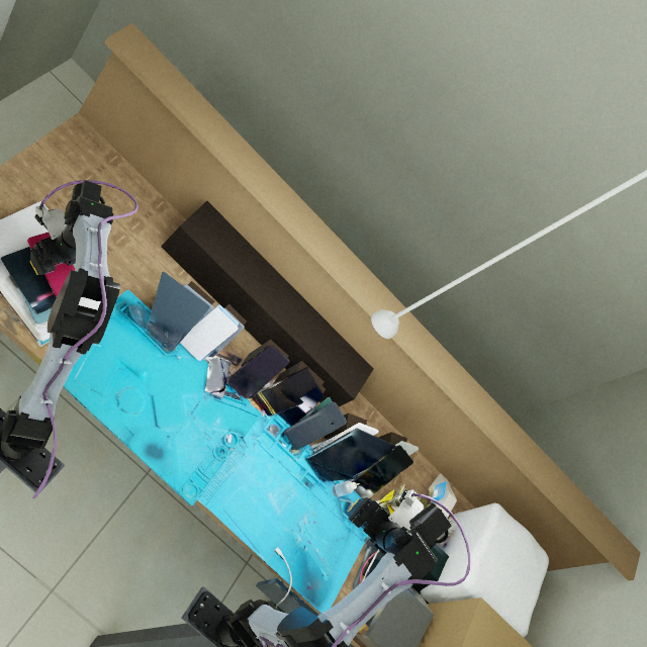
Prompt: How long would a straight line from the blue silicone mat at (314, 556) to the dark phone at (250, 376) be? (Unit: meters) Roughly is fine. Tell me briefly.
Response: 0.5 m

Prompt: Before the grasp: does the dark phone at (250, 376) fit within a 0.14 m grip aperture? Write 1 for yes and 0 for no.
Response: 1

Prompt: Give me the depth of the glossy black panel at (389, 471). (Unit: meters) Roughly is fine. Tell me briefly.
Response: I'd estimate 2.0 m.

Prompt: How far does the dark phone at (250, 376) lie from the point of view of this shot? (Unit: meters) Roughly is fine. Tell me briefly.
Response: It's 1.9 m away.

